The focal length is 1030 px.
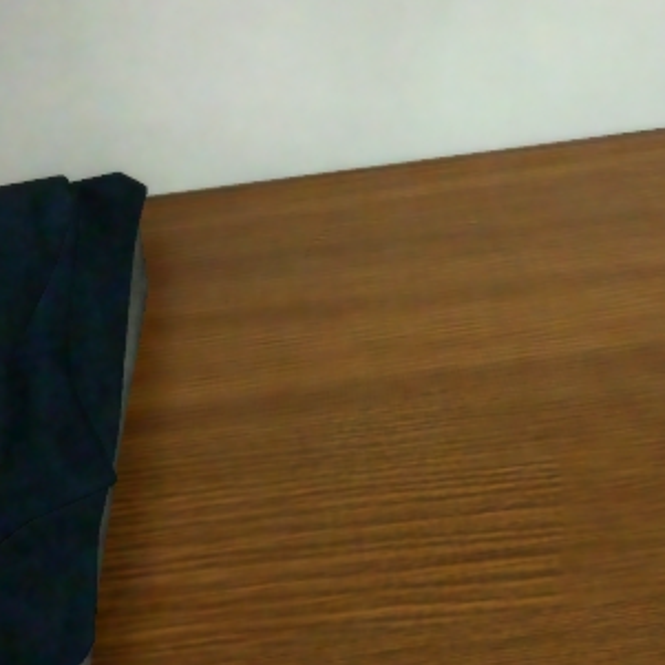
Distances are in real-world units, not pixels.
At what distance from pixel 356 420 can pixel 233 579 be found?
70 mm

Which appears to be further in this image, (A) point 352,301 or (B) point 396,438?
(A) point 352,301

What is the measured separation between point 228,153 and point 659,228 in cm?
18.6

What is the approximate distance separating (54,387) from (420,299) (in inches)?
5.15

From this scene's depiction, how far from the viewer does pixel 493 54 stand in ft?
1.427

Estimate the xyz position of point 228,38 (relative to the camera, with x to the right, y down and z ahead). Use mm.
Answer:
(-41, -117, 428)

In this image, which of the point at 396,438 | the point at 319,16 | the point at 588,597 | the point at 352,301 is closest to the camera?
the point at 588,597

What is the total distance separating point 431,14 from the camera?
425mm

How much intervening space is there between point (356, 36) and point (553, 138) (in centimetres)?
9.8

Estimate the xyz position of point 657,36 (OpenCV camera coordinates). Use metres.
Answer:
(0.136, -0.123, 0.432)

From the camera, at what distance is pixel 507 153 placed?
1.497ft

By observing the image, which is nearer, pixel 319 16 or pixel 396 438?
pixel 396 438

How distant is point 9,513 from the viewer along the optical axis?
29.2cm

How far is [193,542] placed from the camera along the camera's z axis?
0.296 m

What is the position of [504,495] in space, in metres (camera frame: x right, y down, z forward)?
(0.050, 0.047, 0.293)

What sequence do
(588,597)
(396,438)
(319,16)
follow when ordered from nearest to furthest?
(588,597), (396,438), (319,16)

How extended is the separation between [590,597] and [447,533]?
0.044 m

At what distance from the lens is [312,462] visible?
0.316m

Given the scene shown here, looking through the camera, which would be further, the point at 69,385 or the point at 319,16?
the point at 319,16

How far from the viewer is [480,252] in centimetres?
39.6

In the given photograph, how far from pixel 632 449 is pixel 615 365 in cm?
4.0

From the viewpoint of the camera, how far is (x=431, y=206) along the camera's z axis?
42.9 centimetres

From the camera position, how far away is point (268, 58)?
0.434 m
